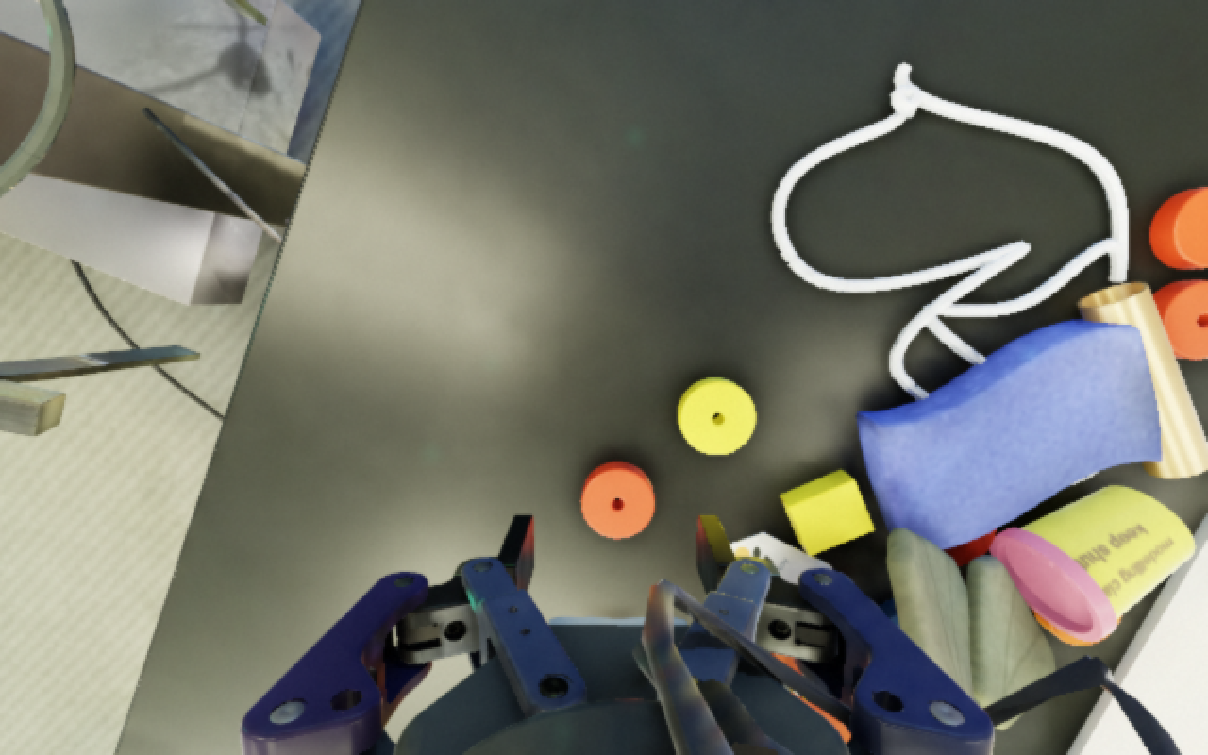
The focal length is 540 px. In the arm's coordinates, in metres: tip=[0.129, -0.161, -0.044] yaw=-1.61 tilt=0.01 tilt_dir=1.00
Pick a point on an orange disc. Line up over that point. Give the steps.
Orange disc: pixel (633, 512)
Spot straight below the gripper: (614, 494)
Error right in the picture ≈ 0.008 m
Error up in the picture ≈ -0.009 m
Picture right, in the arm's axes = (cos(yaw), sin(yaw)) = (cos(-1.61), sin(-1.61)) = (-0.039, -0.999)
Picture up, in the arm's axes = (-sin(yaw), cos(yaw)) = (0.999, -0.039)
Move = error right * picture right + error up * picture up = 0.008 * (-0.039, -0.999) + (-0.009) * (0.999, -0.039) = (-0.009, -0.008) m
New position = tip + move = (0.129, -0.161) + (-0.009, -0.008) = (0.120, -0.169) m
Distance to move = sqrt((-0.009)^2 + (-0.008)^2) = 0.012 m
Already lined up (within 0.02 m)? 0.012 < 0.02, so yes
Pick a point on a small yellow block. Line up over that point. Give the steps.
Small yellow block: pixel (812, 512)
Spot straight below the gripper: (614, 494)
Error right in the picture ≈ 0.089 m
Error up in the picture ≈ -0.007 m
Picture right, in the arm's axes = (cos(yaw), sin(yaw)) = (cos(-1.61), sin(-1.61)) = (-0.039, -0.999)
Picture up, in the arm's axes = (-sin(yaw), cos(yaw)) = (0.999, -0.039)
Move = error right * picture right + error up * picture up = 0.089 * (-0.039, -0.999) + (-0.007) * (0.999, -0.039) = (-0.010, -0.089) m
New position = tip + move = (0.129, -0.161) + (-0.010, -0.089) = (0.119, -0.250) m
Distance to move = sqrt((-0.010)^2 + (-0.089)^2) = 0.090 m
Already lined up (within 0.02 m)? 0.090 >= 0.02, so no
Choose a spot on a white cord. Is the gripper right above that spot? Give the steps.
White cord: pixel (999, 257)
Spot straight below the gripper: (614, 494)
Error right in the picture ≈ 0.166 m
Error up in the picture ≈ 0.107 m
Picture right, in the arm's axes = (cos(yaw), sin(yaw)) = (cos(-1.61), sin(-1.61)) = (-0.039, -0.999)
Picture up, in the arm's axes = (-sin(yaw), cos(yaw)) = (0.999, -0.039)
Move = error right * picture right + error up * picture up = 0.166 * (-0.039, -0.999) + 0.107 * (0.999, -0.039) = (0.100, -0.170) m
New position = tip + move = (0.129, -0.161) + (0.100, -0.170) = (0.229, -0.331) m
Distance to move = sqrt(0.100^2 + (-0.170)^2) = 0.197 m
Lined up (within 0.02 m)? 0.197 >= 0.02, so no
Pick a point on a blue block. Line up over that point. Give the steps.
Blue block: pixel (1088, 410)
Spot straight below the gripper: (614, 494)
Error right in the picture ≈ 0.200 m
Error up in the picture ≈ 0.042 m
Picture right, in the arm's axes = (cos(yaw), sin(yaw)) = (cos(-1.61), sin(-1.61)) = (-0.039, -0.999)
Picture up, in the arm's axes = (-sin(yaw), cos(yaw)) = (0.999, -0.039)
Move = error right * picture right + error up * picture up = 0.200 * (-0.039, -0.999) + 0.042 * (0.999, -0.039) = (0.034, -0.201) m
New position = tip + move = (0.129, -0.161) + (0.034, -0.201) = (0.163, -0.362) m
Distance to move = sqrt(0.034^2 + (-0.201)^2) = 0.204 m
Already lined up (within 0.02 m)? 0.204 >= 0.02, so no
